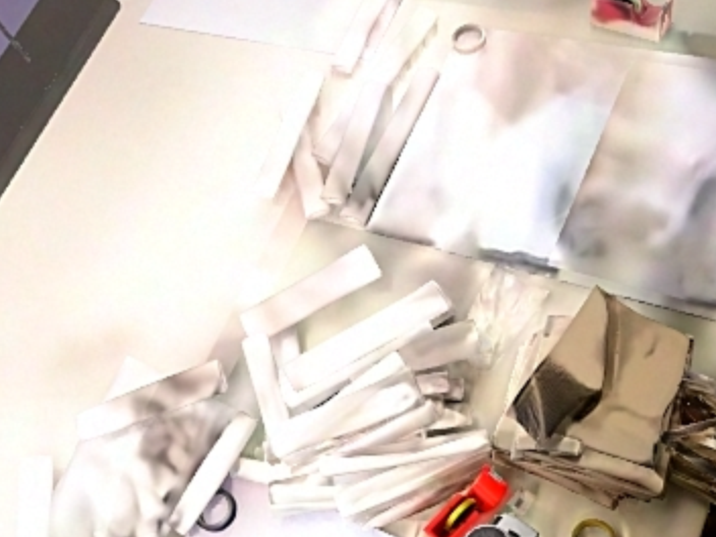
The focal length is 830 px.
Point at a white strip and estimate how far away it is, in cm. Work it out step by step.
Pixel: (413, 446)
Opposite edges: (319, 467), (489, 438)
Size in the image = sqrt((489 - 319)**2 + (467 - 438)**2) = 172 px
Actual size ~ 37.5 cm
Distance = focal length * actual size / size in the image = 830 * 37.5 / 172 = 181.0 cm
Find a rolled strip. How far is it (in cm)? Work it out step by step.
Pixel: (104, 415)
Opposite edges: (77, 427), (223, 374)
Size in the image = sqrt((223 - 77)**2 + (427 - 374)**2) = 155 px
Actual size ~ 39.1 cm
Distance = focal length * actual size / size in the image = 830 * 39.1 / 155 = 209.4 cm
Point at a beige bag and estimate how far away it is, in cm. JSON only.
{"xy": [611, 464], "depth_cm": 162.6}
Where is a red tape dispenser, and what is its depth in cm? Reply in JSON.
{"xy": [476, 501], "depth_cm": 182.7}
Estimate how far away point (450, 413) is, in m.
1.90
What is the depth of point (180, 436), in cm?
206.3
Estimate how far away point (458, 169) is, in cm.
222.2
